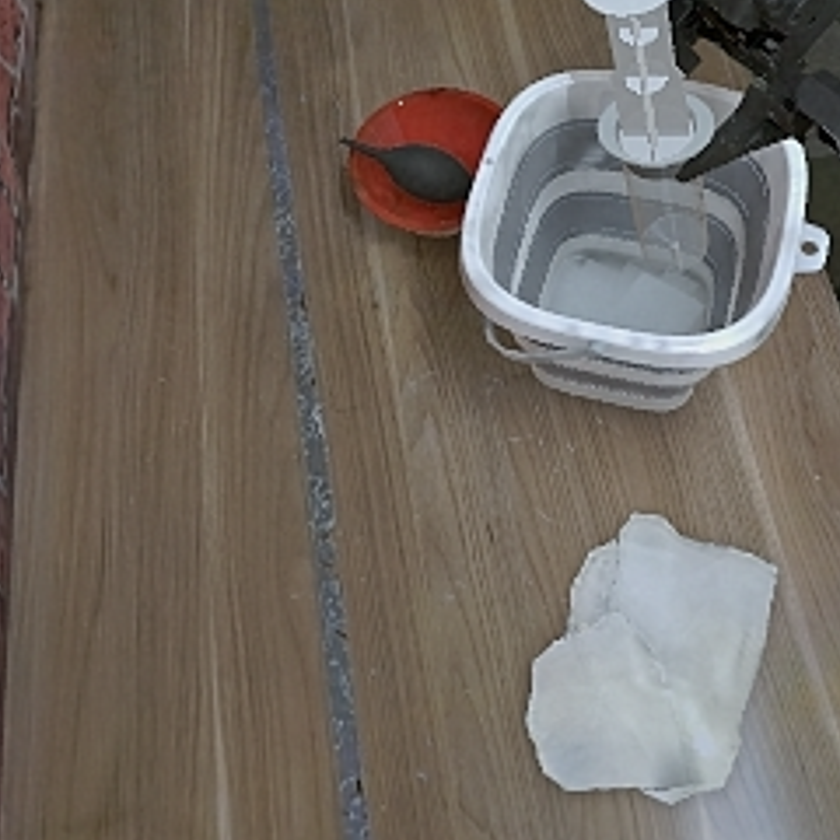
Measure the width of the white cloth at (635, 645) from the image. Use millimetres. -> 143 mm
Camera-to-white cloth at (635, 645) range? Use millimetres. -> 847 mm
